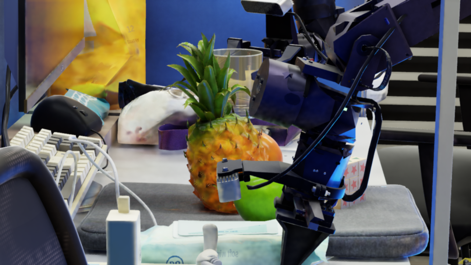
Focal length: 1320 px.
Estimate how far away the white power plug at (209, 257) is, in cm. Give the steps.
Actual size: about 2.1 cm
Edge pixels: (197, 257), (218, 257)
Apparent size = 218 - 197 = 21 px
Depth = focal length * actual size / apparent size = 1320 * 2.1 / 21 = 132.0 cm
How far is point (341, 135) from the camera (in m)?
1.33
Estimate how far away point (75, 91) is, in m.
2.20
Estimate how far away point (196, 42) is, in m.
2.45
